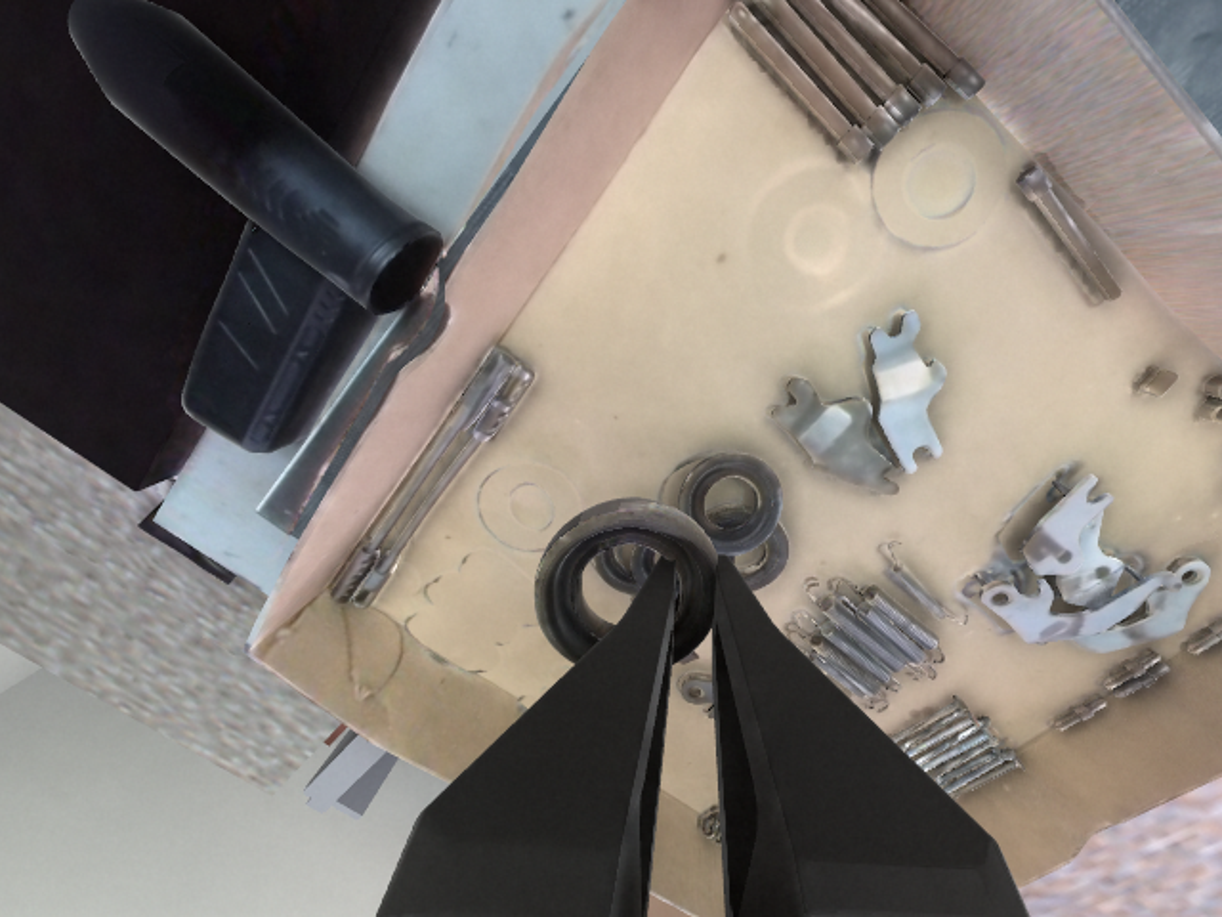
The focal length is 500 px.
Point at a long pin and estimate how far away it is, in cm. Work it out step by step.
Location: (814, 100)
Opposite edges: (731, 7), (864, 155)
Size in the image = sqrt((864 - 731)^2 + (155 - 7)^2) = 199 px
Actual size: about 6.2 cm
Distance = focal length * actual size / size in the image = 500 * 6.2 / 199 = 15.6 cm
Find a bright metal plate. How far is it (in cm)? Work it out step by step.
Location: (900, 394)
Opposite edges: (901, 315), (918, 447)
Size in the image = sqrt((918 - 901)^2 + (447 - 315)^2) = 133 px
Actual size: about 5.4 cm
Distance = focal length * actual size / size in the image = 500 * 5.4 / 133 = 20.3 cm
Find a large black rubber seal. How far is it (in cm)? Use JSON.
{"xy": [554, 612], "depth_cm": 11.3}
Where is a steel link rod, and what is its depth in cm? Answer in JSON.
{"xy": [363, 562], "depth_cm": 24.4}
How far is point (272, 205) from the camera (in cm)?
16.5
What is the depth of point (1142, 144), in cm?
14.0
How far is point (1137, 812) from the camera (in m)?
0.230
